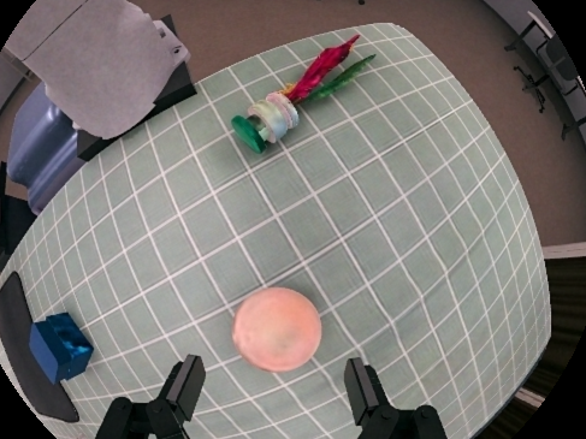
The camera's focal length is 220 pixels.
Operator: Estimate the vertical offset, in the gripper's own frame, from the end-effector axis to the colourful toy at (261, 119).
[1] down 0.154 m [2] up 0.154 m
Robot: [2]
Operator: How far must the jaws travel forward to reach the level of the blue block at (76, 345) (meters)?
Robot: 0.020 m
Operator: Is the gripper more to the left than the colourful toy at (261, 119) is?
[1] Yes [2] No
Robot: [2]
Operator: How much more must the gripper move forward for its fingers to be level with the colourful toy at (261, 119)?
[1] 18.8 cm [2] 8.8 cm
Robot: [2]
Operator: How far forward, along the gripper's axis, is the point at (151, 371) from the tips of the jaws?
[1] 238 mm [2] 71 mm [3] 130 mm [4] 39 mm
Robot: [4]
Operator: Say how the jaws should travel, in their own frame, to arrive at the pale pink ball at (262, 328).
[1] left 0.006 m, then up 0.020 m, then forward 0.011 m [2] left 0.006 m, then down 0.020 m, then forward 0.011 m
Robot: [1]
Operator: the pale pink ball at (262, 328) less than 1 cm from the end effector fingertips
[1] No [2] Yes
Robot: [1]
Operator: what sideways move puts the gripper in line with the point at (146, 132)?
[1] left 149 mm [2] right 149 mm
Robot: [1]
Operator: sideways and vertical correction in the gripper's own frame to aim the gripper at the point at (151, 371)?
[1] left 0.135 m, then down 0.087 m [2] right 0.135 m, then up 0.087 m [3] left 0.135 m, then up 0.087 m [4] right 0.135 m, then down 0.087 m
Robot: [1]
